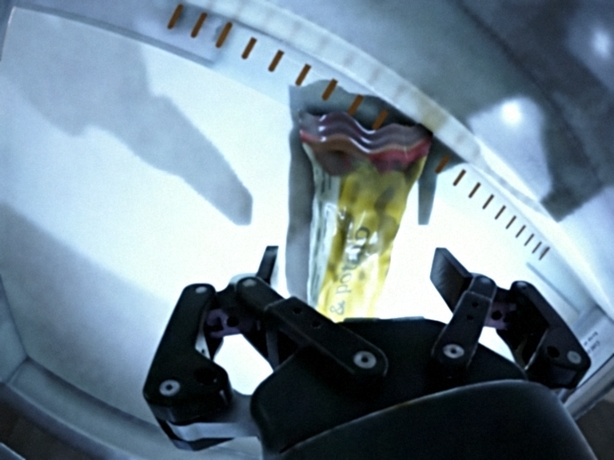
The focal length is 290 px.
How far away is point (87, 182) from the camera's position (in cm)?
15.4

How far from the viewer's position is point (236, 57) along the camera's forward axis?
125mm

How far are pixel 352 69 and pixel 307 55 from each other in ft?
0.109

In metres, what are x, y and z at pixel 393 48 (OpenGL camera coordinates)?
(0.023, 0.048, -0.063)

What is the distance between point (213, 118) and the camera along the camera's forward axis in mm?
140

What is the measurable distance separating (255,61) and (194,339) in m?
0.127

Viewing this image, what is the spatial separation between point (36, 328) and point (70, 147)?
0.283 metres

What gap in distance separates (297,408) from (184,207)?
0.139 meters

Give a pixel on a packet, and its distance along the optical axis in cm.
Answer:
(372, 189), 13.5 cm

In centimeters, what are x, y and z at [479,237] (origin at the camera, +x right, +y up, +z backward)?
(12.0, -0.5, -17.7)

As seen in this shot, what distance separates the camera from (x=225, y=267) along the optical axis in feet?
0.614

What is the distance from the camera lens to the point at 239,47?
4.82 inches

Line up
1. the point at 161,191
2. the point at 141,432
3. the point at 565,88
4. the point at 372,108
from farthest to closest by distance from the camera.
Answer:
the point at 141,432, the point at 161,191, the point at 372,108, the point at 565,88

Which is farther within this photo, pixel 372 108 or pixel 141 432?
pixel 141 432

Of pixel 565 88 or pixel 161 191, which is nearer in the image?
pixel 565 88

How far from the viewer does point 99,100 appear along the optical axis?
0.424 ft

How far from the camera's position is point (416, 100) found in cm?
8.8

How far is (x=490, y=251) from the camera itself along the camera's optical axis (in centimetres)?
18.3
